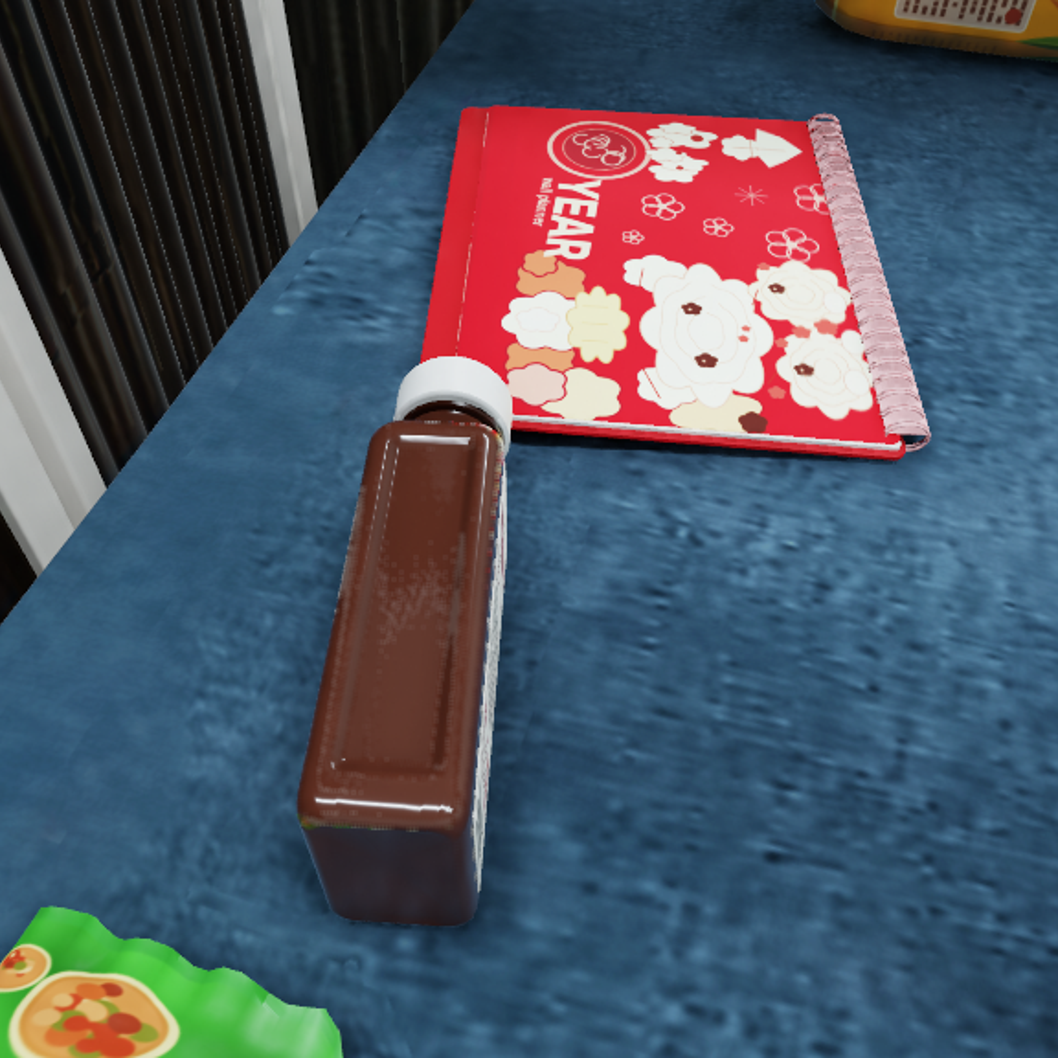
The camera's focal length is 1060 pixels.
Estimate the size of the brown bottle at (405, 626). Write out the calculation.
True size: about 14.6 cm
Opposite edges: (382, 921), (423, 404)
Size in the image = sqrt((423 - 382)^2 + (921 - 404)^2) = 519 px
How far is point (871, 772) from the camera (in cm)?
29.0
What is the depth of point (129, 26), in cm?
58.5
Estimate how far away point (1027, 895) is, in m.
0.27
